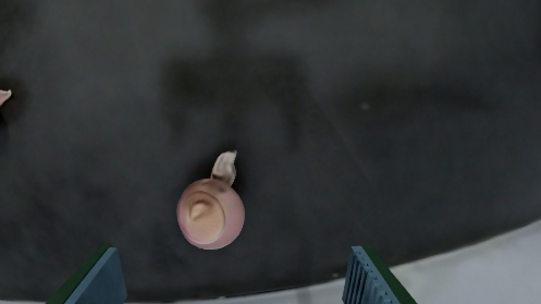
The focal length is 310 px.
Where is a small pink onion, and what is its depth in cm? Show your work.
Pixel: (203, 219)
Opposite edges: (177, 205), (240, 197)
Size in pixels = sqrt((240 - 177)^2 + (205 - 197)^2) = 64 px
Real size: about 3.2 cm
Distance from the camera = focal length * real size / size in pixels = 310 * 3.2 / 64 = 15.5 cm
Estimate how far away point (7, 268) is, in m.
0.205
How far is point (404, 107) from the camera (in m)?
0.152
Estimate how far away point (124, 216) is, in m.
0.180
